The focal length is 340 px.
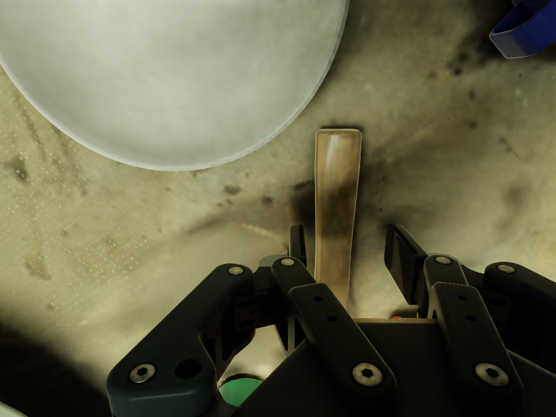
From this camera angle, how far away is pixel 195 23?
168 mm

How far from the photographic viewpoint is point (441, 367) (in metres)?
0.080

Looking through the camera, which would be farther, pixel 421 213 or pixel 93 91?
pixel 421 213

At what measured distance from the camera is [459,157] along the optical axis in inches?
7.64

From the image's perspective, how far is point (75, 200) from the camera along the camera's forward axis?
20.8 cm

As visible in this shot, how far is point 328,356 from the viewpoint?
0.076m

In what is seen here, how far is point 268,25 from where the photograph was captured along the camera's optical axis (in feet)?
0.541

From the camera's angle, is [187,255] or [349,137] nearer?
[349,137]

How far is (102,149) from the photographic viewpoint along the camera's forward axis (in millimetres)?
146

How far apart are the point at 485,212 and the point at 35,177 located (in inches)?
10.56

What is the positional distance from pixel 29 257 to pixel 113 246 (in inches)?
2.24

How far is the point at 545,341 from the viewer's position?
103 mm

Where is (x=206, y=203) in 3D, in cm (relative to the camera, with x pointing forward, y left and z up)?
(20.6, 4.3, 0.3)

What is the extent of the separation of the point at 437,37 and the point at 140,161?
6.20 inches

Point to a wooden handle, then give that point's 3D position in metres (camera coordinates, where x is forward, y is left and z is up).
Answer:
[335,156], at (0.177, -0.030, 0.027)

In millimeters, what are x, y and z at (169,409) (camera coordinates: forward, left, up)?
(73, 23, -43)

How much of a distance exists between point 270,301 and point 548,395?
0.076 meters

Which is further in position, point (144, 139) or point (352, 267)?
point (352, 267)
